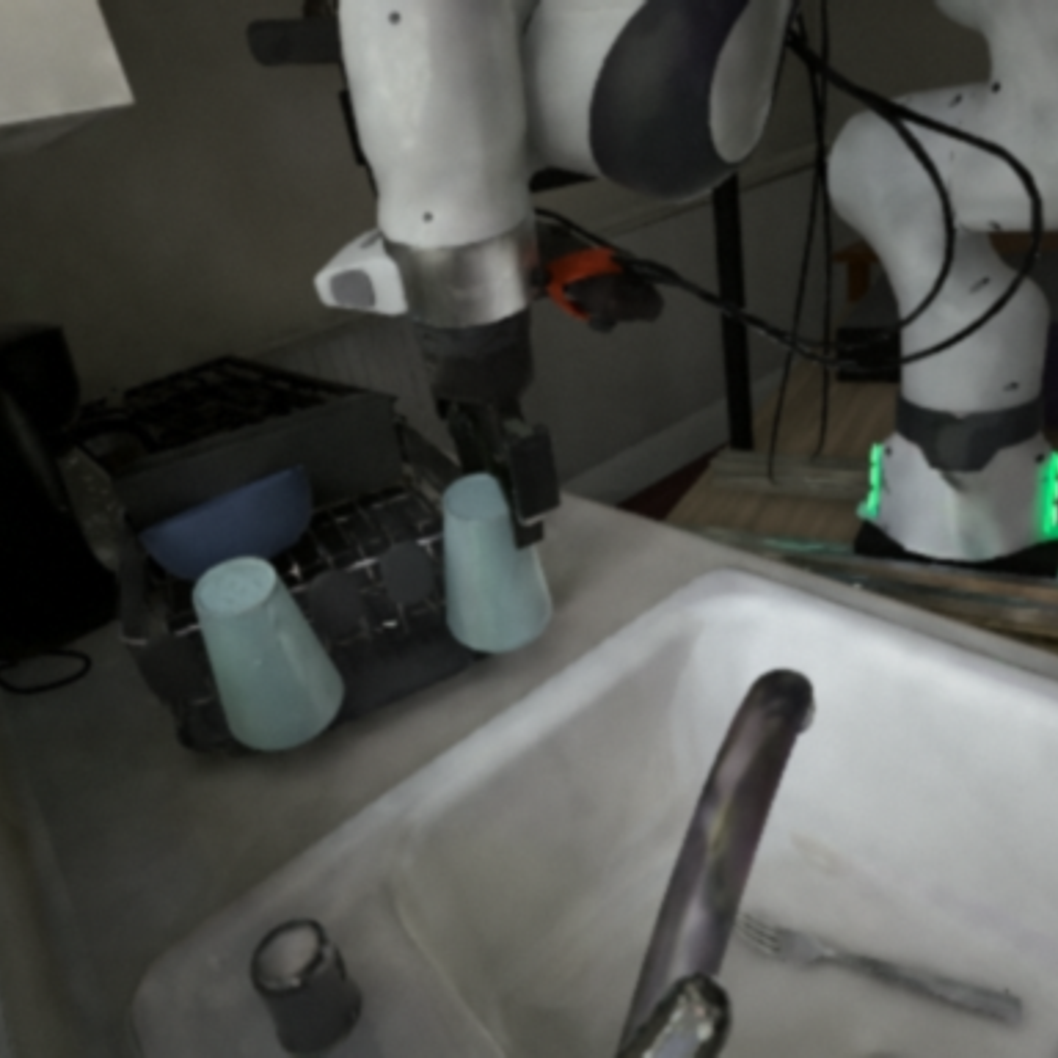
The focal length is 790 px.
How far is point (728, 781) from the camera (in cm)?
32.7
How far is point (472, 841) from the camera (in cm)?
55.8
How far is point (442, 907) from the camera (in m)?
0.546
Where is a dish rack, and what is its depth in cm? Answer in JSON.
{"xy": [403, 574], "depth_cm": 61.4}
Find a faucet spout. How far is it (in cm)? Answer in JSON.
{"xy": [759, 742], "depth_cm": 33.5}
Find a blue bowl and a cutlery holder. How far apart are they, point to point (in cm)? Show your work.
Blue bowl: at (271, 524), depth ≈ 73.3 cm
Cutlery holder: at (180, 480), depth ≈ 83.4 cm
Offset in the image plane ≈ 13.6 cm
Depth offset = 83.4 - 73.3 = 10.1 cm
Distance = sqrt(offset in the image plane^2 + depth offset^2) = sqrt(13.6^2 + 10.1^2) = 16.9 cm
